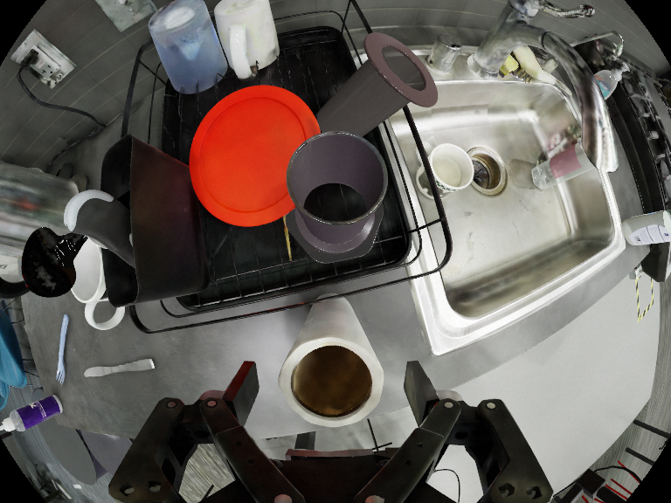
is it lined up with the tall white cylinder seen at [336, 378] within 0.04m or not Yes.
Can you see if the black dish rack seen at [132, 313] is left of the fingertips? Yes.
The thin utensil seen at [142, 362] is the target. How far do I shift sideways and vertically to align? Use a full sentence. Getting the TCP in line with the thin utensil seen at [142, 362] takes 0.295m left and 0.126m down.
if the hand moves 0.2m straight ahead, does it still fall short of the thin utensil seen at [142, 362] No.
To center the gripper on the black utensil holder seen at [175, 242], go left or right? Use a full sentence. With respect to the fingers, the black utensil holder seen at [175, 242] is located on the left.
Along the approach axis only, how far from the fingertips to the black dish rack seen at [132, 313]? Use a full sentence. The fingertips would draw level with the black dish rack seen at [132, 313] after a forward move of 0.048m.
Measured only along the gripper's pointing direction, how far away from the fingertips is the tall white cylinder seen at [336, 378]? Use a full sentence. Along the gripper's pointing direction, the tall white cylinder seen at [336, 378] lies ahead of the fingertips by 0.013m.
Looking at this frame, how far are the fingertips from the point at [466, 233]? Tell me briefly. Measured from the fingertips, the point at [466, 233] is 0.413m away.
